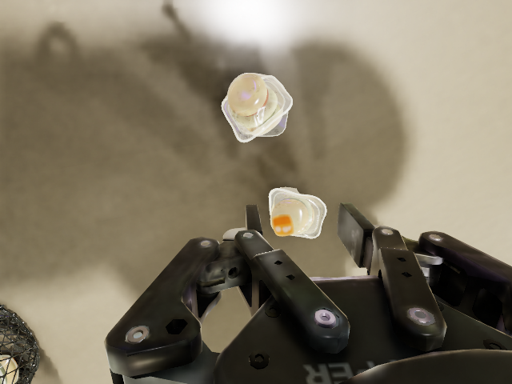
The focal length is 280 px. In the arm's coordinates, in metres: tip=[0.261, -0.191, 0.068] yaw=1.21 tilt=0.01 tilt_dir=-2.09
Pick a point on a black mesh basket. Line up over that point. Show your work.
Black mesh basket: pixel (32, 346)
Where the gripper would land: (295, 214)
Error right in the picture ≈ -0.202 m
Error up in the picture ≈ -0.117 m
Picture right, in the arm's axes = (cos(yaw), sin(yaw)) = (cos(1.21), sin(1.21)) = (0.353, 0.936)
Picture up, in the arm's axes = (-sin(yaw), cos(yaw)) = (-0.936, 0.353)
Move = error right × picture right + error up × picture up = -0.202 × (0.353, 0.936) + (-0.117) × (-0.936, 0.353) = (0.038, -0.230) m
Target = tip + move = (0.261, -0.191) + (0.038, -0.230) = (0.299, -0.421) m
Distance to move = √(0.038² + (-0.230)²) = 0.233 m
Lined up to begin with (within 0.02 m)? 0.233 ≥ 0.02, so no
